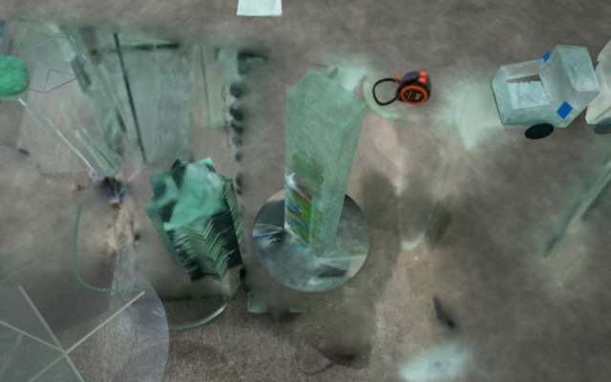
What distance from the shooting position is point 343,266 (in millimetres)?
850

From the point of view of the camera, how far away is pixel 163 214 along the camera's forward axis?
0.674 metres

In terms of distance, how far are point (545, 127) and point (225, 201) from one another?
2.168ft

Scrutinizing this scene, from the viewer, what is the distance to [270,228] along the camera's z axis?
2.883ft

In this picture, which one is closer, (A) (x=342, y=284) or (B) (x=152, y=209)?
(B) (x=152, y=209)

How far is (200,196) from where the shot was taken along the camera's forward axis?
0.689 metres

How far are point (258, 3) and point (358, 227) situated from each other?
23.98 inches

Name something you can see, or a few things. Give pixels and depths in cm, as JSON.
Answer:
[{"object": "model truck", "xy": [572, 76], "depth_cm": 89.5}, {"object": "tall green column", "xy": [316, 207], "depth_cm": 71.3}]

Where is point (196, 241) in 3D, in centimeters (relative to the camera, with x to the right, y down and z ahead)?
(-15.7, 7.2, 70.8)

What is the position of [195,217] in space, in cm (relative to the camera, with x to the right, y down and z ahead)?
(-15.0, 3.6, 67.2)

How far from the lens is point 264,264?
0.847m

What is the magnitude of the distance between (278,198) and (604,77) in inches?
27.50

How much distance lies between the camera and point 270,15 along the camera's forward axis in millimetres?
1140

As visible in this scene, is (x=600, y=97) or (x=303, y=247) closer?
(x=303, y=247)

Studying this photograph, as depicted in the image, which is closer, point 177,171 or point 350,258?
point 177,171

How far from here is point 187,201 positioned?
2.244ft

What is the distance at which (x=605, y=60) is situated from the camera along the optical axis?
3.317ft

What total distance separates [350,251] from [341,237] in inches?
1.23
